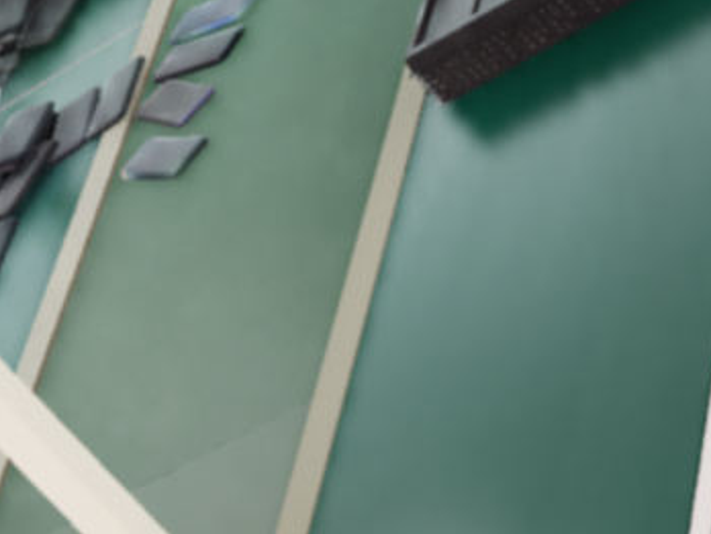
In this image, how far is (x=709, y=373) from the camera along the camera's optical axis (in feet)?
10.337

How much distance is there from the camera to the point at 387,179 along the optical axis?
3.804 metres

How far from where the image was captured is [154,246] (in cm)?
406.8

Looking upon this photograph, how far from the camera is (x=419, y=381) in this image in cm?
346.3

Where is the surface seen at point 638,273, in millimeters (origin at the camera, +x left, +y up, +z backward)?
(-220, -5, -3347)

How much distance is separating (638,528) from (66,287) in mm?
1188

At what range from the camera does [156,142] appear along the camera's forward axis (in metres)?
4.249

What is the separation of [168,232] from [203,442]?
0.449 meters

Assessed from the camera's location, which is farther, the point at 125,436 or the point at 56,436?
the point at 125,436

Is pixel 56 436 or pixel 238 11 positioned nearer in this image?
pixel 56 436

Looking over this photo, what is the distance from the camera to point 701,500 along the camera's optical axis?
3.043m

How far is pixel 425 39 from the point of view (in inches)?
151.68

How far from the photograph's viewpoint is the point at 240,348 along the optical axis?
3758 mm

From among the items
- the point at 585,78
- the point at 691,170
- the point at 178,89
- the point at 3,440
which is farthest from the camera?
the point at 178,89

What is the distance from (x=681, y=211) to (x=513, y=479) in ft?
0.930

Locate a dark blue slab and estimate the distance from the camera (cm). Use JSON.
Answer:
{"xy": [225, 13], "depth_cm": 438.9}

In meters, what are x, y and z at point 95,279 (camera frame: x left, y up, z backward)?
(0.249, -0.012, -4.107)

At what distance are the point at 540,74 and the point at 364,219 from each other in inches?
7.84
